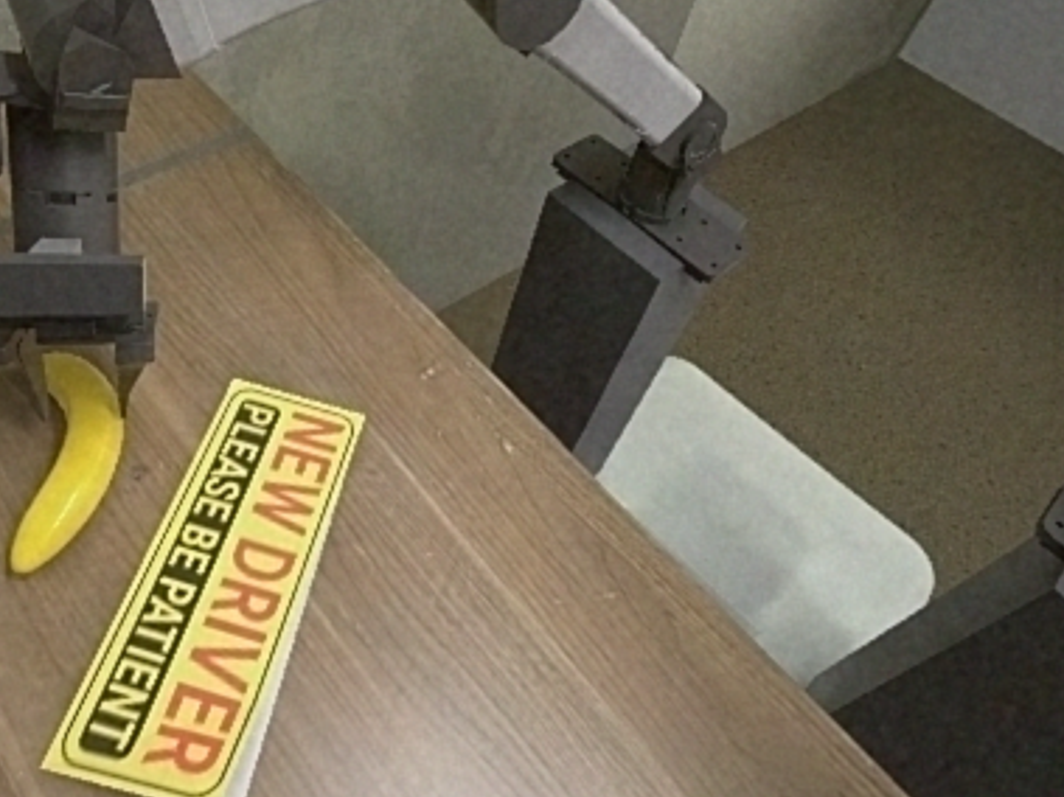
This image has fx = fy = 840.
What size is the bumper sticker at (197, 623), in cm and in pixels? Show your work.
Real size ≈ 26.2 cm
Opposite edges: (128, 791), (292, 395)
Apparent size = √((292 − 128)² + (791 − 395)²) = 429 px
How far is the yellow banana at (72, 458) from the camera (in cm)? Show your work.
Real size ≈ 13.0 cm
Opposite edges: (57, 552), (88, 362)
Apparent size = √((88 − 57)² + (552 − 362)²) = 193 px
Distance from the camera = focal length × real size ÷ apparent size = 840 × 13.0 ÷ 193 = 56.6 cm
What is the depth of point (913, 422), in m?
1.798
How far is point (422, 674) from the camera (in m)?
0.507
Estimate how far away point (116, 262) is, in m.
0.405
